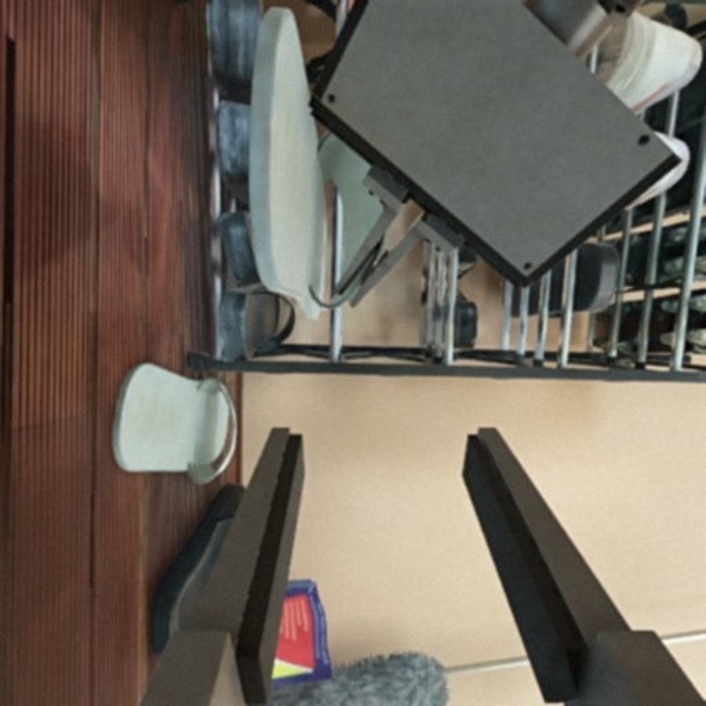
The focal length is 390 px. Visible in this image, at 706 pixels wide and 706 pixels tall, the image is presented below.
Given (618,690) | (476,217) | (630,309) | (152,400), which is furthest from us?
(630,309)

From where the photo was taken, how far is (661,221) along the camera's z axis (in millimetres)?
514

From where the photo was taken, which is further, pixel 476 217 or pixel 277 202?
pixel 476 217

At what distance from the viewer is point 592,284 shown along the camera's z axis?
0.437 m

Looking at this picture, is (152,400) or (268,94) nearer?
(268,94)

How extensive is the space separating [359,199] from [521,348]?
40.4 centimetres

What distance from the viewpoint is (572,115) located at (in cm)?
16.7

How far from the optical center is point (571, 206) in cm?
18.6

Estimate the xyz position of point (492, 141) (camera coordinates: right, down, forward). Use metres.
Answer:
(0.065, -0.099, 0.181)

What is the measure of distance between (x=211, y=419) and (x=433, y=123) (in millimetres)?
476

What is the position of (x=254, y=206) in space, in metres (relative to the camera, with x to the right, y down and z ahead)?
(-0.032, -0.048, 0.128)

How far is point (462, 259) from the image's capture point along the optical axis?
46.3 centimetres

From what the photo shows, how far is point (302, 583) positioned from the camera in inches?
26.27

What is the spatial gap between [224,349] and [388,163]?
12.54 inches

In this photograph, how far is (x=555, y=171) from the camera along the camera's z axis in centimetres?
18.1

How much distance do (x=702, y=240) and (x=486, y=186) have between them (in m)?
0.461

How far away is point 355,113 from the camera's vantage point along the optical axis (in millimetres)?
193
